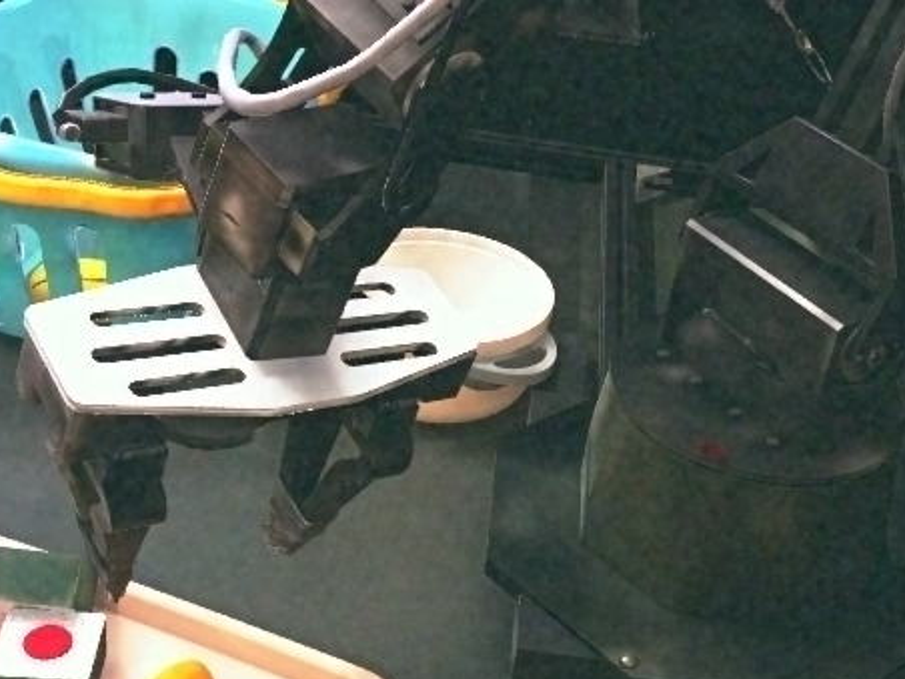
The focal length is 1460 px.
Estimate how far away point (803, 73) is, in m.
0.985
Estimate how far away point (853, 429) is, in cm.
57.8
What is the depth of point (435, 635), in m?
0.623
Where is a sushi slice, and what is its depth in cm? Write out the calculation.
Pixel: (57, 581)
Edge pixels: (34, 608), (41, 550)
Apparent size = √((41 - 34)² + (608 - 550)²) = 58 px
Actual size ≈ 2.2 cm
Distance from the camera = focal length × actual size / apparent size = 1460 × 2.2 / 58 = 55.4 cm
